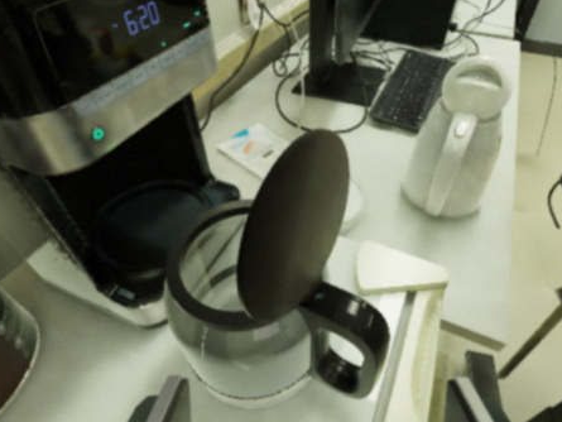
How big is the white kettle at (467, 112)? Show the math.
True size ≈ 28.2 cm
Opposite edges: (434, 214), (487, 55)
Size in the image = √((487 − 434)² + (214 − 55)²) = 168 px
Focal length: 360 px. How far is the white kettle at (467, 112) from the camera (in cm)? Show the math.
Depth = focal length × true size / size in the image = 360 × 28.2 / 168 = 60.4 cm
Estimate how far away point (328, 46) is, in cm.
102.5
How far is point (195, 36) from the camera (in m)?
0.314
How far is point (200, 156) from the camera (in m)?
0.470
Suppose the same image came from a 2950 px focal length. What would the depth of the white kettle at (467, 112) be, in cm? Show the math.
Depth = focal length × true size / size in the image = 2950 × 28.2 / 168 = 495.2 cm
